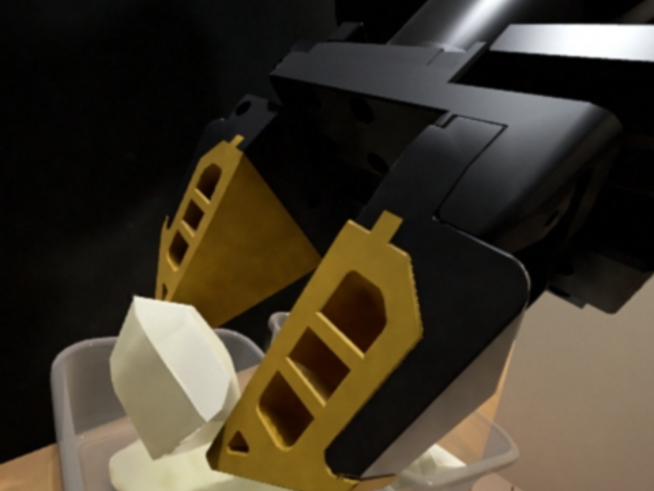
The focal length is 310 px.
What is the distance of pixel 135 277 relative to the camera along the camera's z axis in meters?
0.173

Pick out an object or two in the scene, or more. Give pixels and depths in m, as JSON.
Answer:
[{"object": "pale faceted chunk", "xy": [173, 344], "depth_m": 0.063}]

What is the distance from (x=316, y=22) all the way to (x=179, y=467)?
11.92 inches

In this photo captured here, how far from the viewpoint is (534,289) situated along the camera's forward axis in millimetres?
77

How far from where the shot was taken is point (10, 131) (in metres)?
0.109

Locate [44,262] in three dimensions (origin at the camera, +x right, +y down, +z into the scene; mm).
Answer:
(-143, 9, 129)

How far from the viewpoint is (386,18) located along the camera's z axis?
0.149 m

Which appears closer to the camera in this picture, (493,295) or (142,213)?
(493,295)

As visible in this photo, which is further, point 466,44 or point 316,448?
point 466,44

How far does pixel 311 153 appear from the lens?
10.1 cm

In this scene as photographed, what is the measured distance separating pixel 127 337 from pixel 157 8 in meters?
0.162

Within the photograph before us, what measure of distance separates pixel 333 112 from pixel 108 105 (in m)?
0.130

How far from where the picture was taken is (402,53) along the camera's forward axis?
0.227ft

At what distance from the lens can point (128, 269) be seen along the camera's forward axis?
0.551ft

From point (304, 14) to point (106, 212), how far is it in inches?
7.42

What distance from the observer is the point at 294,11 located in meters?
0.222

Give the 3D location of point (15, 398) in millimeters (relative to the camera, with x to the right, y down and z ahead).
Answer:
(-171, 84, 131)

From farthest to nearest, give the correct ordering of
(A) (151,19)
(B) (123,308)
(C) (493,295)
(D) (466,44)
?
(B) (123,308) > (A) (151,19) > (D) (466,44) > (C) (493,295)
